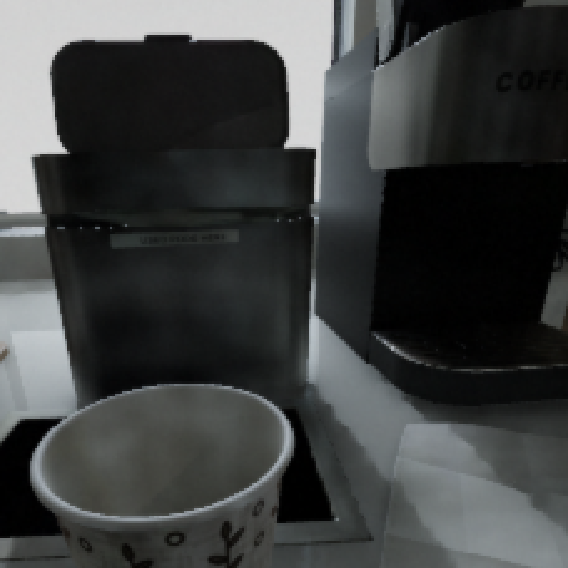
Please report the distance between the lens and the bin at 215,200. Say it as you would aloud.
Three hundred eighty-four millimetres.
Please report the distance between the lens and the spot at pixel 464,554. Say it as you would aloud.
Two hundred twenty-eight millimetres.
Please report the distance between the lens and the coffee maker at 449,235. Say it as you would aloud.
Four hundred ninety-six millimetres.
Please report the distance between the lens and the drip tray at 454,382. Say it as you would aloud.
Three hundred ninety-six millimetres.
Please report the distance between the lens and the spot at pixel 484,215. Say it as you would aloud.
Five hundred millimetres.
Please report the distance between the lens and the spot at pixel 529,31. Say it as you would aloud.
Three hundred fifty-three millimetres.
